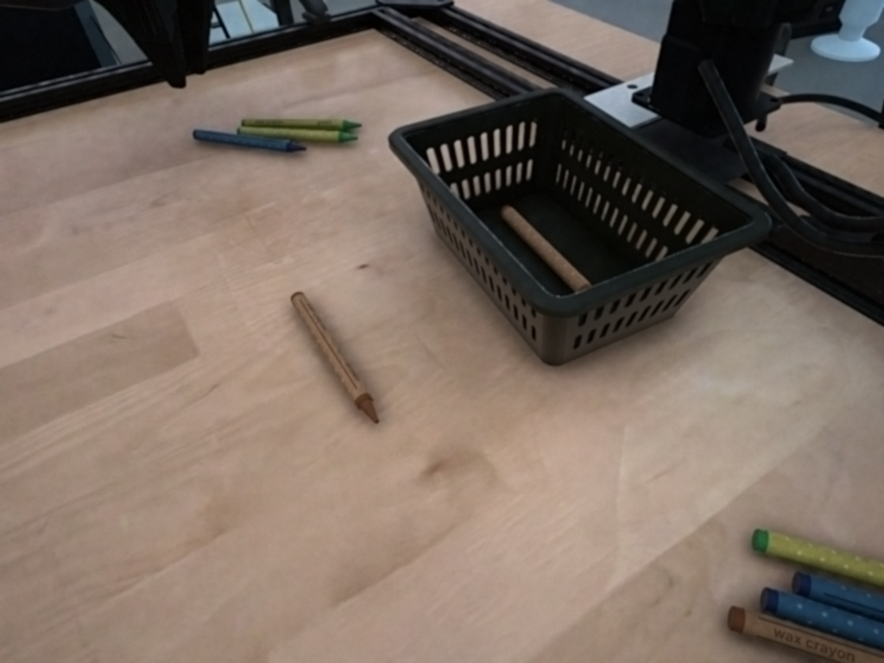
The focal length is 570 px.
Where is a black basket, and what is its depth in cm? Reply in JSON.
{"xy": [492, 243], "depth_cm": 22.9}
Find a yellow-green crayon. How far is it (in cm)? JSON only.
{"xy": [868, 569], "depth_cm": 18.5}
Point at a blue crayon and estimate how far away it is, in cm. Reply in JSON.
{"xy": [252, 140], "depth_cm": 40.5}
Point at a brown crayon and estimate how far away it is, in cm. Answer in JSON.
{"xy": [842, 653], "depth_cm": 16.9}
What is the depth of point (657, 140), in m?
0.364
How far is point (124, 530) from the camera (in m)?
0.213
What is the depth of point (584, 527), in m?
0.206
